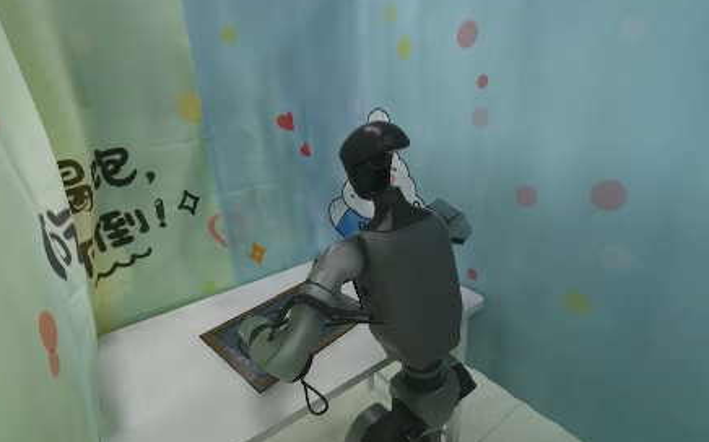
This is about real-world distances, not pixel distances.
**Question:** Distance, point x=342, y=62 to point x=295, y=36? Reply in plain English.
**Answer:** 199 mm or so.

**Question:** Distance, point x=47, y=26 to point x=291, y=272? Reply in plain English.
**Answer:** 915 mm or so.

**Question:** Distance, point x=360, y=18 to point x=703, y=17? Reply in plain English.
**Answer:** 920 mm or so.

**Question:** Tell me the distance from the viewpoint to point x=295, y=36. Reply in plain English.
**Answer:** It's about 1131 mm away.

